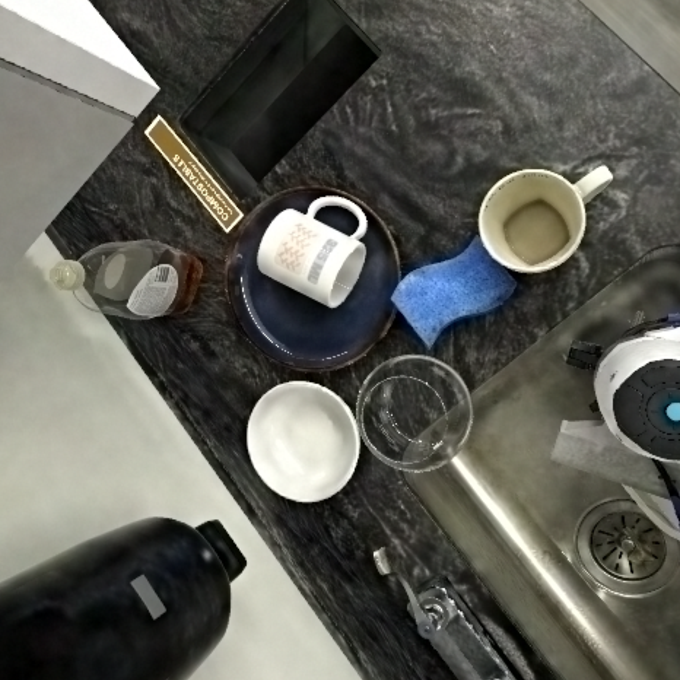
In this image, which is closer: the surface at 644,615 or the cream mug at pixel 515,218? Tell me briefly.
Looks like the cream mug at pixel 515,218.

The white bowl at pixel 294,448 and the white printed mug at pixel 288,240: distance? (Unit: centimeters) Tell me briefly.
26.0 cm

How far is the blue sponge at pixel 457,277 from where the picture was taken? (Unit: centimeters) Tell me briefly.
67.8 cm.

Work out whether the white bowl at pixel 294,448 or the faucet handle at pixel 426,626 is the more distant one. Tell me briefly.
The white bowl, by depth.

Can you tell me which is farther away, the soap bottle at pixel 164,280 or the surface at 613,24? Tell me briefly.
The surface at 613,24 is further.

